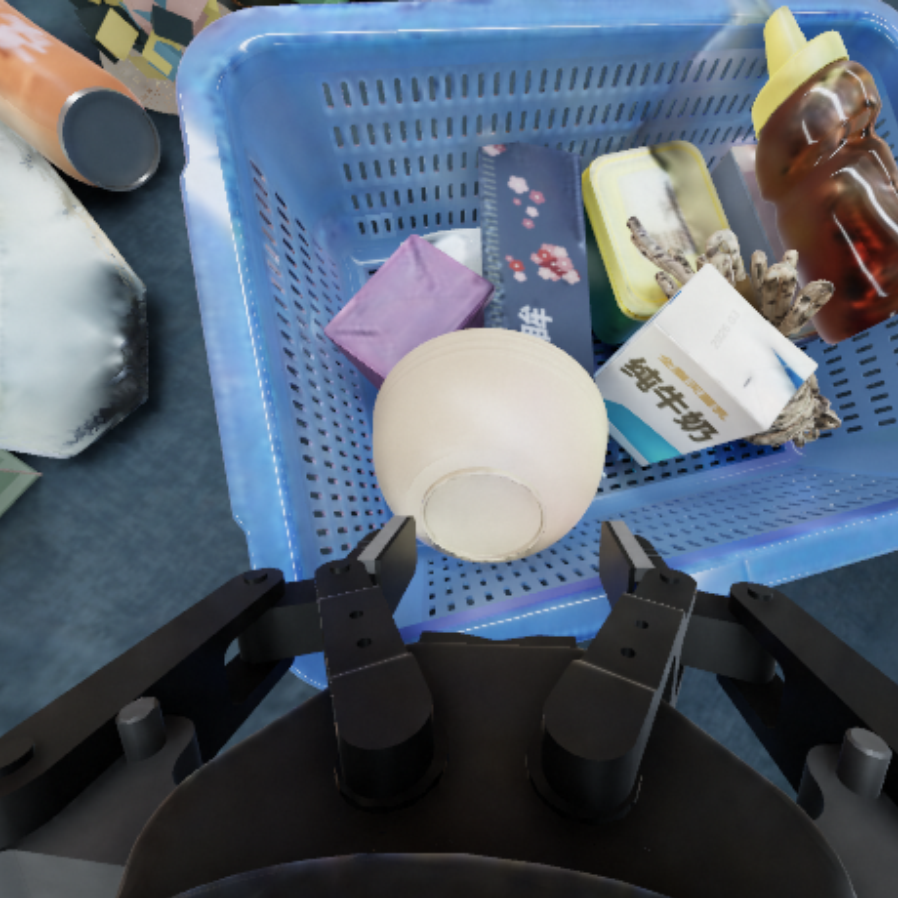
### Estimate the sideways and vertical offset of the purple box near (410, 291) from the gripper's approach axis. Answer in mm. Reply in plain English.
Aligning the claw with the purple box near (410, 291) in gripper coordinates takes 48 mm to the left and 95 mm up.

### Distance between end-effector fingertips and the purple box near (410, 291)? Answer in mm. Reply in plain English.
The separation between the fingertips and the purple box near (410, 291) measures 128 mm.

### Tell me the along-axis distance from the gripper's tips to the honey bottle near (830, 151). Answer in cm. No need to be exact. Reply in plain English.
Moving straight along its axis, the tool tip reaches the level of the honey bottle near (830, 151) after 8 cm.

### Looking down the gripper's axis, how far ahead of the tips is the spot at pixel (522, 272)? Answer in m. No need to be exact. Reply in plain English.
Ignoring sideways offset, the spot at pixel (522, 272) is ahead of the fingertips along the approach axis by 0.09 m.

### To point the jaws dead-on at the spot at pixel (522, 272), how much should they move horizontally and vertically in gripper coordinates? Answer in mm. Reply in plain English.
The sideways and vertical offset from the gripper's axis to the spot at pixel (522, 272) is 4 mm to the right and 108 mm up.

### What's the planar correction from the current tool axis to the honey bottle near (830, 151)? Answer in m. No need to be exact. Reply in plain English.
In the gripper's frame, pointing the fingers straight at the honey bottle near (830, 151) calls for a shift of 0.14 m to the right and 0.15 m up.

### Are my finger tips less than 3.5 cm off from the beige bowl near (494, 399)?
No.

